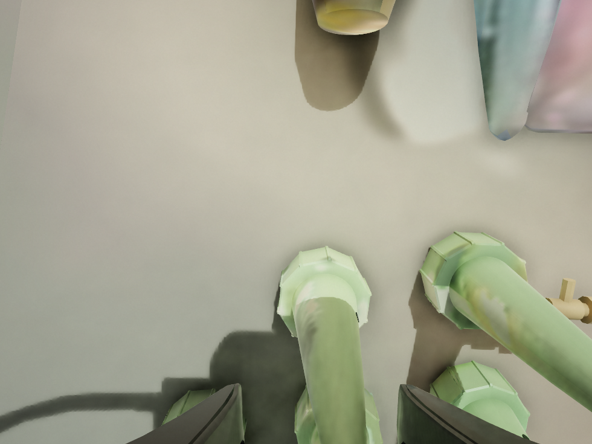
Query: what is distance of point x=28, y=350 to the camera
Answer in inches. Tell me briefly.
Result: From the viewpoint of this photo, point x=28, y=350 is 6.1 in away.
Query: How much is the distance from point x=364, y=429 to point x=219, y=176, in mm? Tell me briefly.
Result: The distance from point x=364, y=429 to point x=219, y=176 is 95 mm.
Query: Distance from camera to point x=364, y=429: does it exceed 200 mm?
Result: no
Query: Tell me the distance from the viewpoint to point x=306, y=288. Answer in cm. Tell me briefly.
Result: From the lens, point x=306, y=288 is about 12.5 cm away.
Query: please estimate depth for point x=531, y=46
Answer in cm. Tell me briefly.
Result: Measured from the camera, point x=531, y=46 is 11.3 cm away.
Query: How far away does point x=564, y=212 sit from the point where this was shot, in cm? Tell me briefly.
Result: Seen from the camera, point x=564, y=212 lies at a depth of 14.2 cm.
